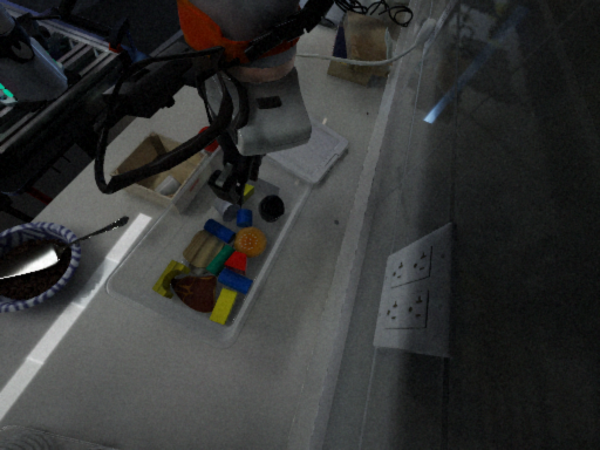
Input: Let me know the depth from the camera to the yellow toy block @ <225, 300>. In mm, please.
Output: Roughly 422 millimetres.
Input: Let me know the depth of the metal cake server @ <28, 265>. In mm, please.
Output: Roughly 381 millimetres.
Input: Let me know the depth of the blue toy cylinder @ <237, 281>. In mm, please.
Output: Roughly 428 millimetres.
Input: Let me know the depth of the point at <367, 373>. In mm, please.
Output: Roughly 258 millimetres.
